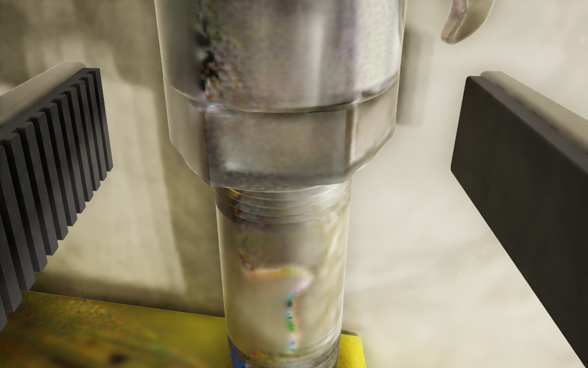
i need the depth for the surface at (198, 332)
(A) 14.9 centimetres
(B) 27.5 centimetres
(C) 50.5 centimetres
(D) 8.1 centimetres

A

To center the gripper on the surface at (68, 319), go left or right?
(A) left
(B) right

A

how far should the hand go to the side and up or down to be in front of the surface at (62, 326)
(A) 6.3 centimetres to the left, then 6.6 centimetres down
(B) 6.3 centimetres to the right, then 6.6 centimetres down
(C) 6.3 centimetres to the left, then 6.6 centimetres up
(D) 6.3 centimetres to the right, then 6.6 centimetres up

A

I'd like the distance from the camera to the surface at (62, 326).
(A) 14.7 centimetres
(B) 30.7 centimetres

A

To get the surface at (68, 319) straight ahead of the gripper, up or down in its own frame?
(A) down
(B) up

A

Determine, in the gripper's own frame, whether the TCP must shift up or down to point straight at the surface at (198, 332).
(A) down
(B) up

A

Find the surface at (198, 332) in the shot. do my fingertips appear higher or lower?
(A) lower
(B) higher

B

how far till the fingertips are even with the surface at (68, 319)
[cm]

0.9 centimetres.

